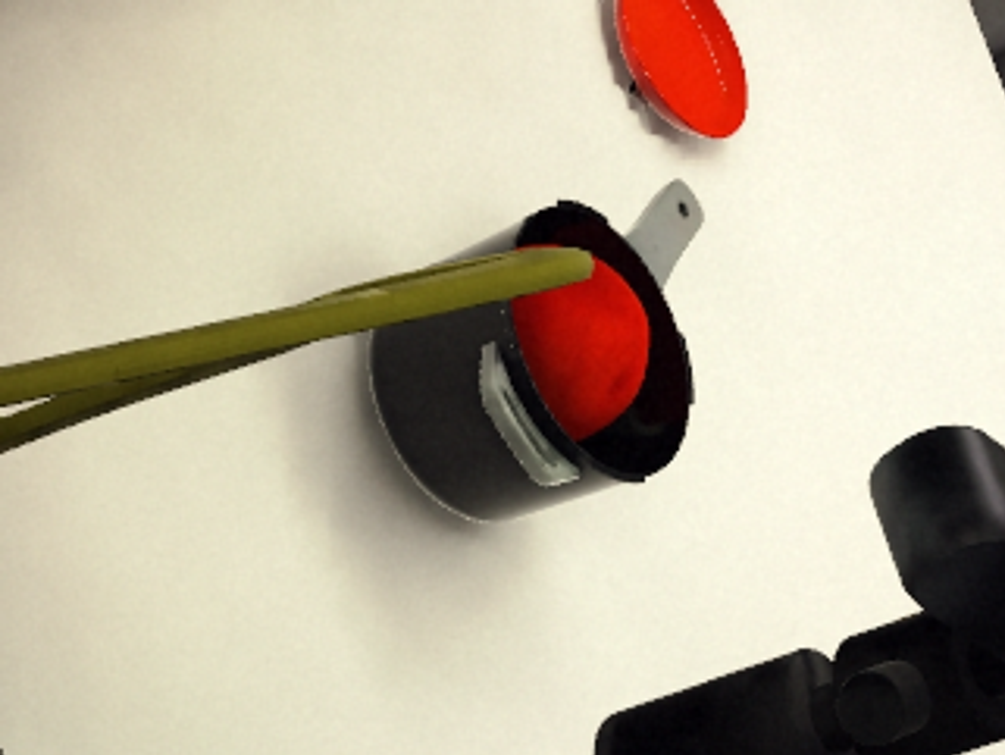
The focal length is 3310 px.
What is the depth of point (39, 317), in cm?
117.1
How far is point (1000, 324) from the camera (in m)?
1.782
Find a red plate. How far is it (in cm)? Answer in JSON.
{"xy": [684, 89], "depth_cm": 157.9}
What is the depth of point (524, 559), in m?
1.363
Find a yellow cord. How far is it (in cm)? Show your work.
Position in the image: (411, 296)
Endpoints: (23, 404), (548, 247)
Size in pixels = sqrt((548 - 23)^2 + (404 - 247)^2) = 548 px
Physical size ≈ 8.4 cm
Distance from the camera = focal length * physical size / size in pixels = 3310 * 8.4 / 548 = 50.7 cm
